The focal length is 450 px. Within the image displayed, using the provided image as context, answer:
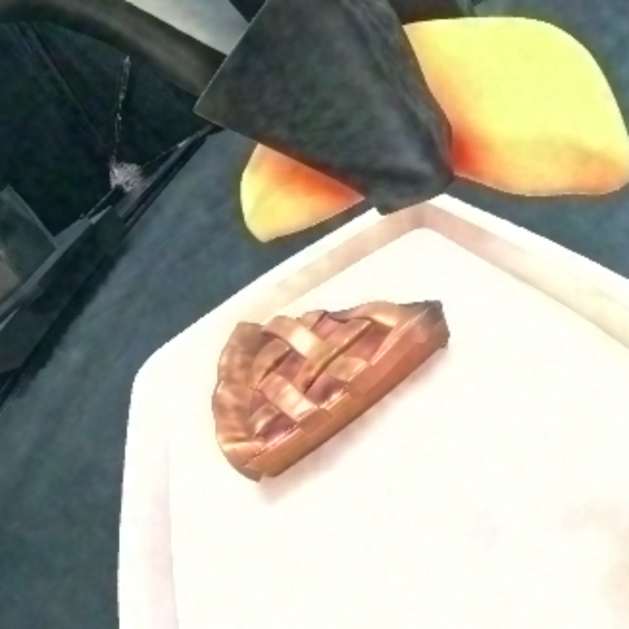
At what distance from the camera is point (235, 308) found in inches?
7.14

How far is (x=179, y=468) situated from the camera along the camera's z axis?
0.141 metres

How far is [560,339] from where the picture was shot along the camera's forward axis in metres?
0.105

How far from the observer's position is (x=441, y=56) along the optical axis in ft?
0.179

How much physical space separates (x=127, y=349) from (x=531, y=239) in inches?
8.06

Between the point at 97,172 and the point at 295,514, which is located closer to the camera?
the point at 295,514

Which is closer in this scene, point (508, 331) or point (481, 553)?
point (481, 553)

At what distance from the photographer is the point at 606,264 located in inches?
4.43

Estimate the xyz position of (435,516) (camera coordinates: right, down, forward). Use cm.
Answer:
(2.6, 4.5, 9.0)

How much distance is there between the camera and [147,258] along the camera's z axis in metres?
0.341

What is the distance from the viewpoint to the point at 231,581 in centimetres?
10.0

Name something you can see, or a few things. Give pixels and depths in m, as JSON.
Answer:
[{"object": "brown triangular wedge", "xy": [308, 391], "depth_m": 0.118}]

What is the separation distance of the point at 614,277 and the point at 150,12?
0.110 metres

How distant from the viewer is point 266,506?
114 mm

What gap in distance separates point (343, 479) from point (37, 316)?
27.2 cm

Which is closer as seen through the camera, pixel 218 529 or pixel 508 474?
pixel 508 474

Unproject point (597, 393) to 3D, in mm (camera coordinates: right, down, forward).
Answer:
(64, 21, 90)

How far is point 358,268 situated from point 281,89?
133mm
